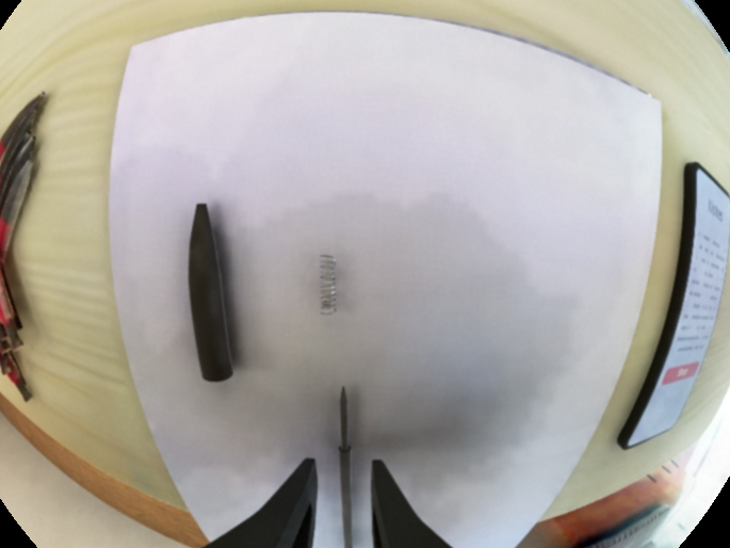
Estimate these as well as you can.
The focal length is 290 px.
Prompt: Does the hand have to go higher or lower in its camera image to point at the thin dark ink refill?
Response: down

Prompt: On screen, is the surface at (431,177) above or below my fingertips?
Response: above

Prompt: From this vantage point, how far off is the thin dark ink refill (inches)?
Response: 3.8

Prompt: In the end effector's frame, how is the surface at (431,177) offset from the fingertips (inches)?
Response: right 1.0, then up 3.5, then forward 0.5

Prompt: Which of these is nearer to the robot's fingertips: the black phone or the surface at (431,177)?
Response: surface at (431,177)

